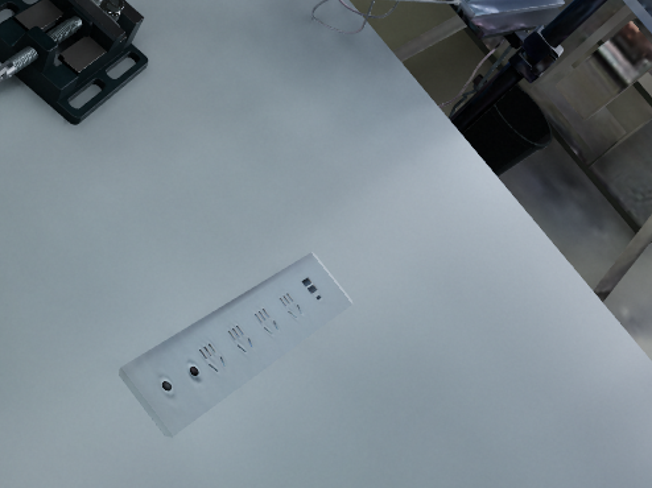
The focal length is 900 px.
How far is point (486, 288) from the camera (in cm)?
109.7
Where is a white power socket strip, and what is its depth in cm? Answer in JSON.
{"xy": [294, 304], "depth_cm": 87.5}
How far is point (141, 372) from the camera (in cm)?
72.3
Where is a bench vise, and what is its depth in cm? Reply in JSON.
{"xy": [34, 50], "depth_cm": 79.9}
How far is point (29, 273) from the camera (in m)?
0.714
